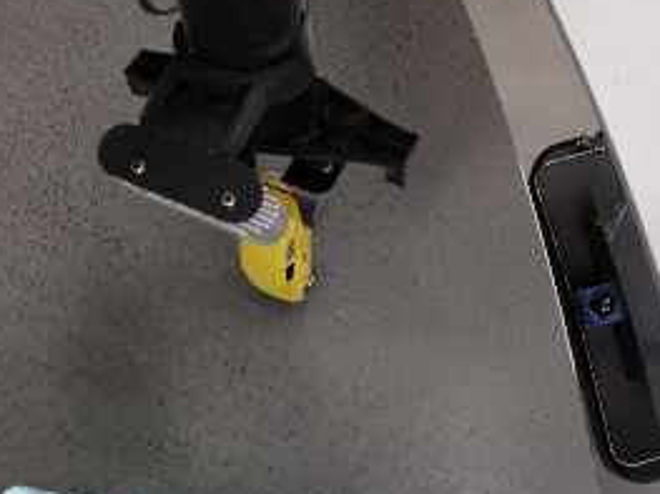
I want to know how far the spot at <214, 462> is from the camera. (in centimetres) Leave out the unit.
Answer:
51.1
Camera distance of the spot at <641, 282> (centimetres)? Leave out the unit.
Answer:
106.9
What is the Euclidean distance between the spot at <515, 442> and the spot at <96, 485> (centimetres)? Leave out the unit.
Answer:
29.0
What depth would a depth sensor at the camera report for the spot at <653, 58> (centimetres)? Leave out the unit.
Answer:
62.4
how far away is the spot at <345, 3> from the camera in this shot
(in centimetres) Leave out the unit.
Answer:
58.3
